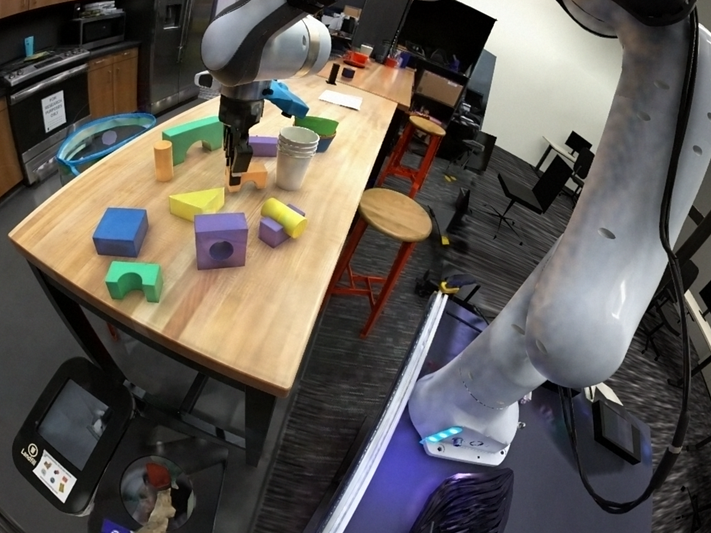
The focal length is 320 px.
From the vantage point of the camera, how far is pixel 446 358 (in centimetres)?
60.0

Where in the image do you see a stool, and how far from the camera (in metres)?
[416, 222], 1.290 metres

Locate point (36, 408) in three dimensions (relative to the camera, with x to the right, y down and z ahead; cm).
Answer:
(-84.5, 37.4, 46.8)

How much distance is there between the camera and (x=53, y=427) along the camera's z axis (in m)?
0.524

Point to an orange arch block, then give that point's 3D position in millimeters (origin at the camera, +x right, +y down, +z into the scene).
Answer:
[256,172], at (-188, -178, 563)

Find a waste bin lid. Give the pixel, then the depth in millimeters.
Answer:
(76, 488), 403 millimeters

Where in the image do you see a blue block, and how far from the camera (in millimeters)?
(116, 227), 386 millimeters

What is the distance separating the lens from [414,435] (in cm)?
46.9

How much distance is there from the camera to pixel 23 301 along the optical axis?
1.026 m

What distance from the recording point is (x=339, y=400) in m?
1.359

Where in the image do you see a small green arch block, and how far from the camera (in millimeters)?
(134, 275), 354 millimeters

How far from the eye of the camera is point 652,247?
0.572 feet

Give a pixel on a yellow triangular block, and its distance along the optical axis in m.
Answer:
[213, 201], 0.503 m

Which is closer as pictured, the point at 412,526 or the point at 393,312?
the point at 412,526

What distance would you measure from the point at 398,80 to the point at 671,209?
227.3 cm

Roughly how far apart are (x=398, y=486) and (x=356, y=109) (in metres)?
1.246

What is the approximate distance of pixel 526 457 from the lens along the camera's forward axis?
0.480 metres

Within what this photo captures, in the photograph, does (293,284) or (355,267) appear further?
(355,267)

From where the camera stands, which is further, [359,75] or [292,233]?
[359,75]

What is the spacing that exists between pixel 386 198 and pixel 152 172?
97.8 centimetres

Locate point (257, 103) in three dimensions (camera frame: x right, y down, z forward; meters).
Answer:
(-0.156, -0.262, 0.446)

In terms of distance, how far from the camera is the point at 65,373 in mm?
573

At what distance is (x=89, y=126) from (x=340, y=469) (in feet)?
4.947
